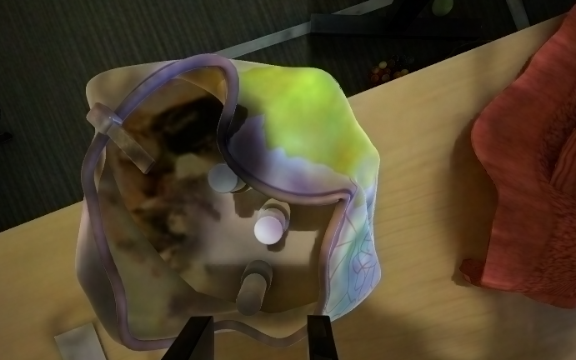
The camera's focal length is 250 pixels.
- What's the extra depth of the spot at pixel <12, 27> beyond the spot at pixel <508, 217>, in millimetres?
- The distance from the camera to the spot at pixel <12, 27> minus the distance to the spot at pixel <508, 217> comes out to 788 millimetres.
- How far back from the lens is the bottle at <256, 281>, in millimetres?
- Looking through the camera, the bottle at <256, 281> is about 151 millimetres away.
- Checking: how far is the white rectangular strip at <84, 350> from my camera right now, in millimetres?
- Along the camera's viewing axis, the white rectangular strip at <84, 350> is 229 millimetres out.
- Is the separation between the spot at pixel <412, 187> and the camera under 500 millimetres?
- yes
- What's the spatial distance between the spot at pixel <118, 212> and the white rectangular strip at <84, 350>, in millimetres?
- The white rectangular strip at <84, 350> lies at a distance from the spot at pixel <118, 212> of about 147 millimetres.
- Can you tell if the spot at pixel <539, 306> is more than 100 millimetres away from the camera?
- yes
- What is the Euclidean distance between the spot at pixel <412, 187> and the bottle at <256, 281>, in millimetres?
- As the crow flies, the spot at pixel <412, 187> to the bottle at <256, 281> is 157 millimetres.
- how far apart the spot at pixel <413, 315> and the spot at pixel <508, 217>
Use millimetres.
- The straight-line distance between the spot at pixel <413, 315> and the spot at pixel <508, 217> is 117 millimetres.
